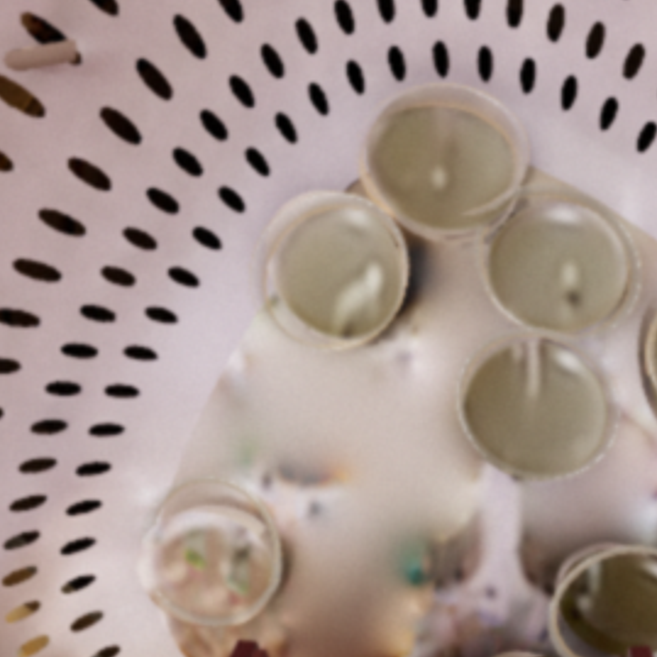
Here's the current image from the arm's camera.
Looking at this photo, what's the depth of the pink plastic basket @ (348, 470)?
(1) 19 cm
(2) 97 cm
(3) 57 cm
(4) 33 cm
1
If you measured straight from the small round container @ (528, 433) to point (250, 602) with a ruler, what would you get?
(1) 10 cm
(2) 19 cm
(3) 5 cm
1
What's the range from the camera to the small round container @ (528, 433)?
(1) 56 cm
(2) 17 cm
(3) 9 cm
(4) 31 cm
2
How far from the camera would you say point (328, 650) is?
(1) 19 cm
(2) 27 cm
1
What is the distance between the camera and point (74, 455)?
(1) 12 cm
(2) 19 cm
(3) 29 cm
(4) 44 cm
2
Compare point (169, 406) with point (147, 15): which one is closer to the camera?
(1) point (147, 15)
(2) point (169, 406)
1
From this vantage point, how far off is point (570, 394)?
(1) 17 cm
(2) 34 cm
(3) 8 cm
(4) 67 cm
1
